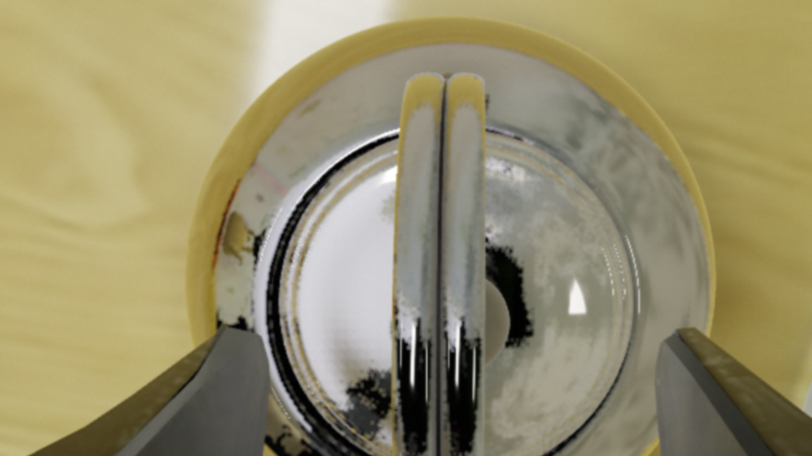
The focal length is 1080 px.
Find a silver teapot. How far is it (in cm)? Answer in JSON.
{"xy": [434, 286], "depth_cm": 16.2}
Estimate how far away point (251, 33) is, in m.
0.306
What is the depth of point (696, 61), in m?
0.310
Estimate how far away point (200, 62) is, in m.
0.307
